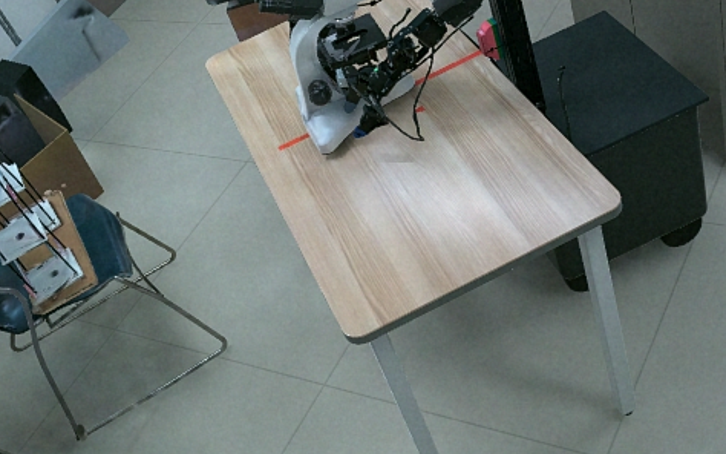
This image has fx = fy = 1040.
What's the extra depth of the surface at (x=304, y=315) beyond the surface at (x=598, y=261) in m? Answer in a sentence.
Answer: Depth difference is 0.92 metres.
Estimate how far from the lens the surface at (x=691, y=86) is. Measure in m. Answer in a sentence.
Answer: It's 2.52 metres away.
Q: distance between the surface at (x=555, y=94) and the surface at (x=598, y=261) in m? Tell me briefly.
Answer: Best guess: 0.66 metres.
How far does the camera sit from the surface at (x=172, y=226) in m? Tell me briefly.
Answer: Around 3.56 metres.
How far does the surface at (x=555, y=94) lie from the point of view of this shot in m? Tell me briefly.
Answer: About 2.65 metres.
